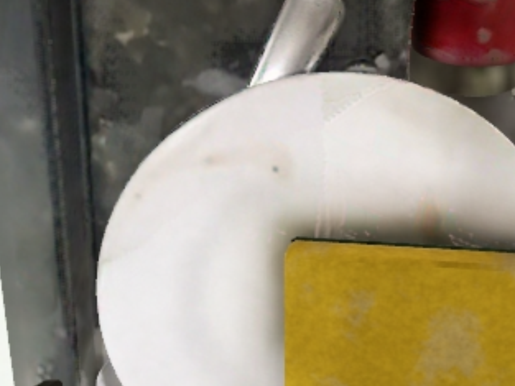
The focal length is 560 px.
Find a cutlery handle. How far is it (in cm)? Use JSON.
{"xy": [306, 17], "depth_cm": 20.0}
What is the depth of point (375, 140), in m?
0.206
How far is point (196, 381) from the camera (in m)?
0.234
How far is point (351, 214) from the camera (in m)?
0.221
